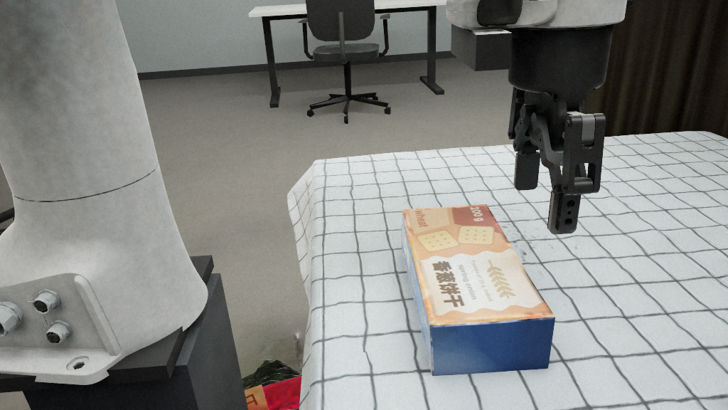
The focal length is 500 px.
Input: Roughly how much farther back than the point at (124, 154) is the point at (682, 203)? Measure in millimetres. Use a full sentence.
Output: The point at (682, 203) sits deeper in the scene than the point at (124, 154), by 256 millimeters.
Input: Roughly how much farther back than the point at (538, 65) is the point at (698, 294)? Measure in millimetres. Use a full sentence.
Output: The point at (698, 294) sits deeper in the scene than the point at (538, 65), by 90 millimeters.
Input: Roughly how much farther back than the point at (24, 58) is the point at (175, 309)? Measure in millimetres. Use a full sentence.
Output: The point at (175, 309) sits deeper in the scene than the point at (24, 58), by 125 millimeters.
